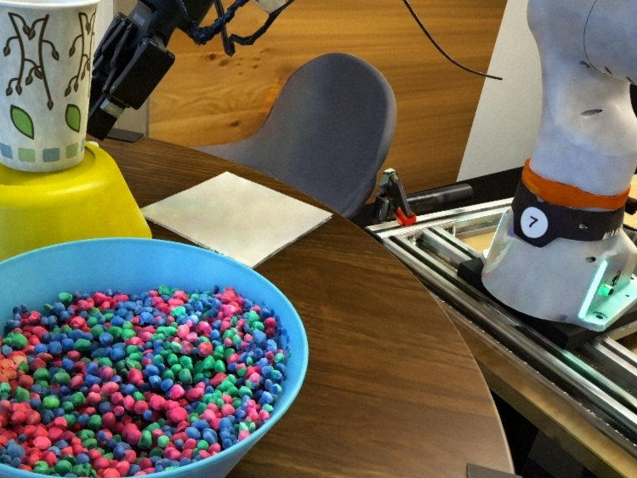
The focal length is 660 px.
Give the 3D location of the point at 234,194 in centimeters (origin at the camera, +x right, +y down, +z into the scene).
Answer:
(-7.6, -4.0, 59.1)

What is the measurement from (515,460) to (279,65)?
6.050 ft

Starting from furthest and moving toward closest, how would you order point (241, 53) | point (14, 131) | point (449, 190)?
1. point (241, 53)
2. point (449, 190)
3. point (14, 131)

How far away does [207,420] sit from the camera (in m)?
0.294

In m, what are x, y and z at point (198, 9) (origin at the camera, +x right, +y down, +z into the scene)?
(-0.105, -0.202, 0.574)

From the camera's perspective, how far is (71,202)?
42.3cm

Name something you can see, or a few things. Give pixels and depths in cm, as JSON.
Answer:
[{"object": "paper cup", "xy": [25, 66], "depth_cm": 39.8}, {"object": "white napkin", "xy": [214, 205], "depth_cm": 56.8}]

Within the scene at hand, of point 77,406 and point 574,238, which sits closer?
point 77,406

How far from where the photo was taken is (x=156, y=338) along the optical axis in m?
0.339

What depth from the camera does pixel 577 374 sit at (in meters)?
0.749

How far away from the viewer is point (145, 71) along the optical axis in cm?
54.3

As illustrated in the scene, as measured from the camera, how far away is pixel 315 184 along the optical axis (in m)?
2.072

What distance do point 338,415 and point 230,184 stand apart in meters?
0.297

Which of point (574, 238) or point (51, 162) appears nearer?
point (51, 162)

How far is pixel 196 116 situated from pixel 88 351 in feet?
6.771

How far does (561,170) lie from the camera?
2.436 ft

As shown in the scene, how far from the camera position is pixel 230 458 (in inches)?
10.05

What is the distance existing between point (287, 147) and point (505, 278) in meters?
1.486
